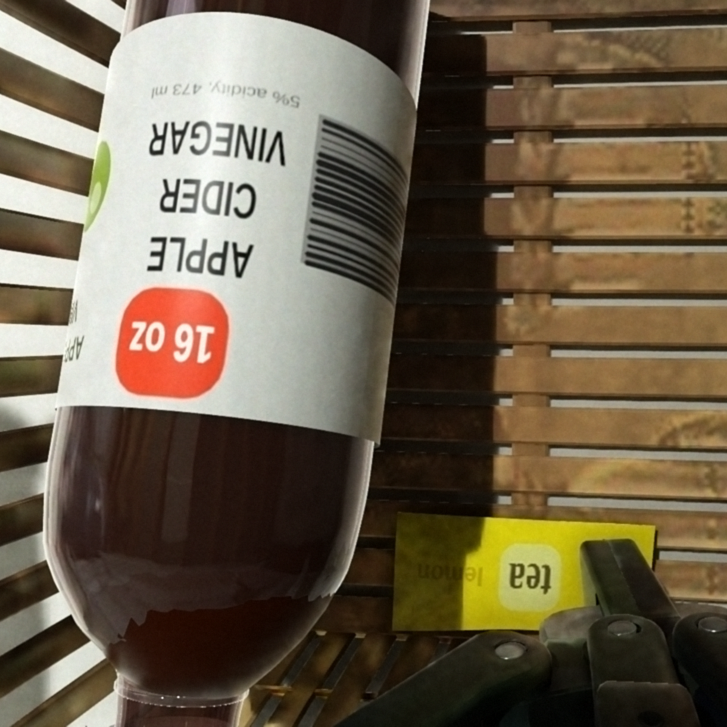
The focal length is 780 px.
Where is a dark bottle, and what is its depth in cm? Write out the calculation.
Position in the image: (286, 178)
Edges: (66, 340), (387, 376)
Span in pixels = √((387 - 66)² + (376 - 340)²) = 323 px
True span ≈ 5.6 cm
Depth = focal length × true span / span in pixels = 780 × 5.6 / 323 = 13.5 cm
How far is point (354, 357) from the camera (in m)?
0.13
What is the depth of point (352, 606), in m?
0.20
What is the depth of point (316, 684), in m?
0.19
